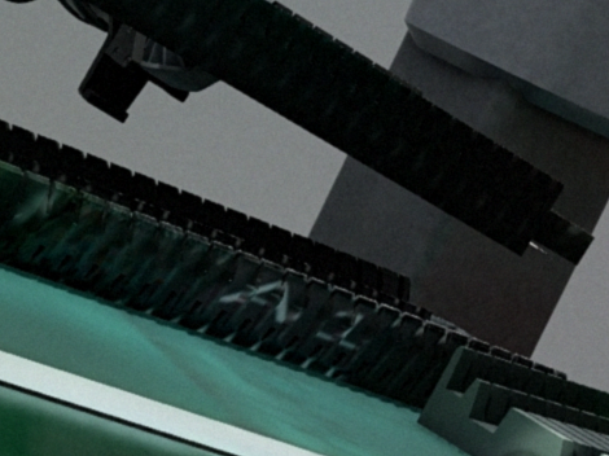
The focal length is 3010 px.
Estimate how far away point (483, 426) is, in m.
1.317
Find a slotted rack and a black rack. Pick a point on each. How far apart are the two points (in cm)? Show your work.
Slotted rack: at (553, 447), depth ≈ 128.8 cm
Black rack: at (195, 13), depth ≈ 128.7 cm
Difference across the image ≈ 24.1 cm
Depth difference = 128.8 - 128.7 = 0.1 cm
Total distance = √(difference across the image² + depth difference²) = √(24.1² + 0.1²) = 24.1 cm
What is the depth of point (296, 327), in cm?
132.6
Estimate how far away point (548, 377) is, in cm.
138.6
